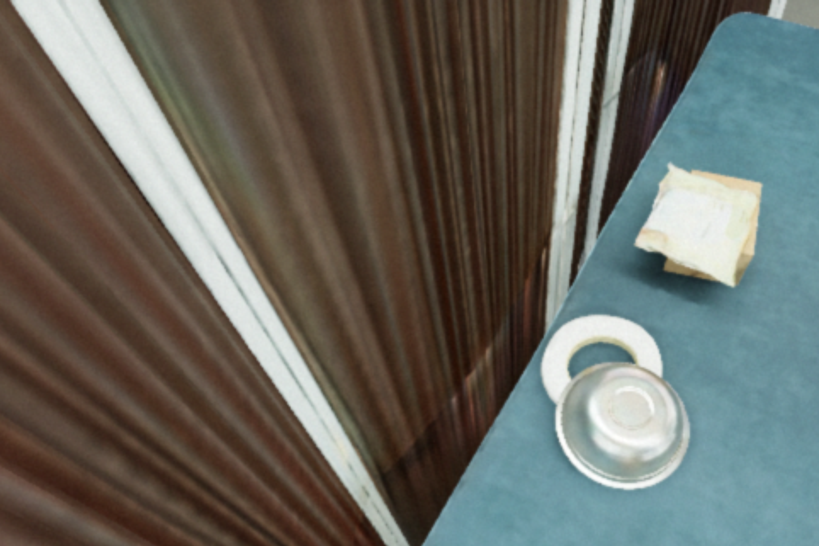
The width of the silver bowl at pixel (x=619, y=402) is 13 cm.
The distance from the camera to the white ring at pixel (x=556, y=383) is 65 cm.
